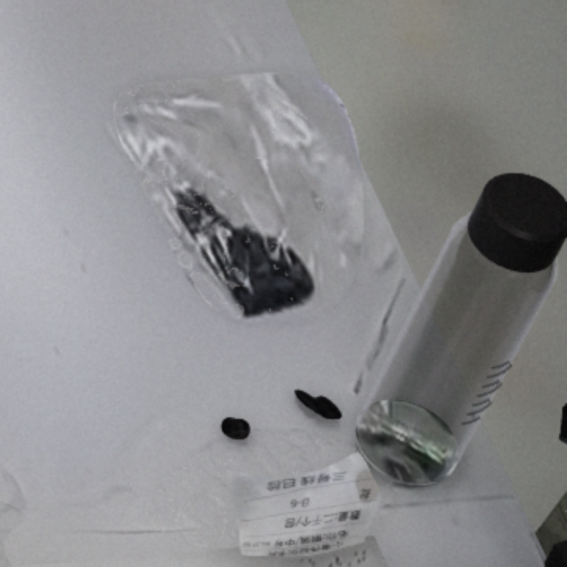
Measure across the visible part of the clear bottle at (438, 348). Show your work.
Actual span ~ 7.1 cm
Edge pixels: (401, 329), (502, 380)
Apparent span = sqrt((502 - 401)**2 + (380 - 329)**2) = 113 px
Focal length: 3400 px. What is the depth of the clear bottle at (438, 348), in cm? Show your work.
Depth = focal length * actual span / apparent span = 3400 * 7.1 / 113 = 213.6 cm
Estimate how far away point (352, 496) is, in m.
2.112
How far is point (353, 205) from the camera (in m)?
2.366
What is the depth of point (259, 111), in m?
2.403
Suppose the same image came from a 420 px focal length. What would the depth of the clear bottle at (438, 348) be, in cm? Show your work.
Depth = focal length * actual span / apparent span = 420 * 7.1 / 113 = 26.4 cm
